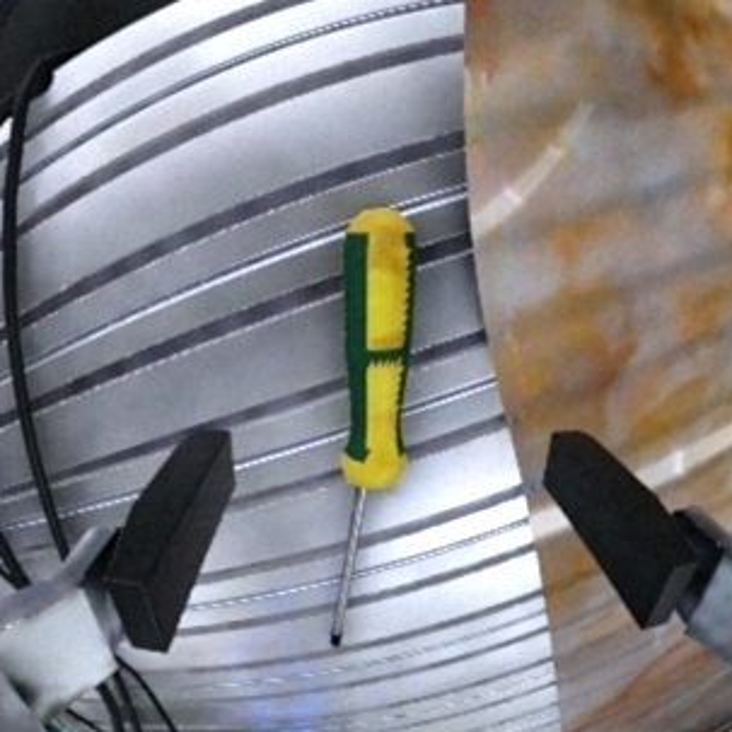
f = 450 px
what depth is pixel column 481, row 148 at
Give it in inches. Close to 5 in.
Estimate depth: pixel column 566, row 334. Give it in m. I'd say 0.18 m.
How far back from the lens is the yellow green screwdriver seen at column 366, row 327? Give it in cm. Depth: 15 cm.
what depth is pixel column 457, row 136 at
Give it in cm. Depth: 17 cm.
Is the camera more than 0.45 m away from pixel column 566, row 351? no
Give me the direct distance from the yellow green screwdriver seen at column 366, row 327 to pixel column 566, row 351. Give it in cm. It comes to 9 cm.
